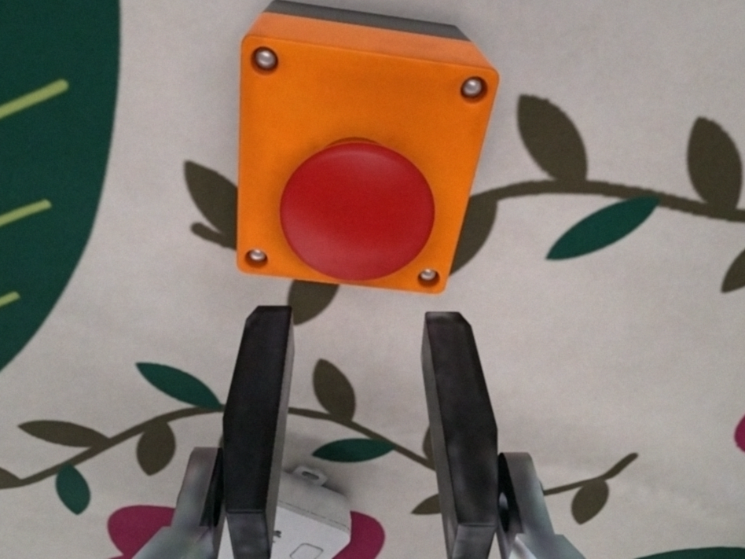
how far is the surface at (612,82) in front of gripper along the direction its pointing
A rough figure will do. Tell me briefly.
11 centimetres or so.
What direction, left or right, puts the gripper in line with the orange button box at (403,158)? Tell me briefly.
right
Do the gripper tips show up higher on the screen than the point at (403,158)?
No.
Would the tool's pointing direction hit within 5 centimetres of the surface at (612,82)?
No
